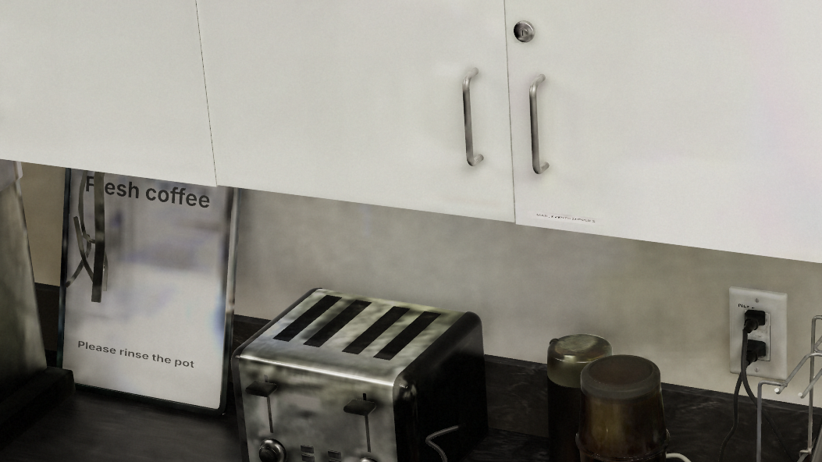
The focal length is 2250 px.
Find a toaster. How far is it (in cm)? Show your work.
Location: (310, 414)
Edge pixels: (232, 378), (487, 418)
Size in the image = √((487 - 232)² + (418 - 378)²) = 258 px
Physical size ≈ 35.3 cm
Distance from the camera = focal length · physical size / size in the image = 2250 · 35.3 / 258 = 307.8 cm
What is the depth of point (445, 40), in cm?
248.9
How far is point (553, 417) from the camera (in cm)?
291.2
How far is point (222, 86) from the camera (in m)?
2.663
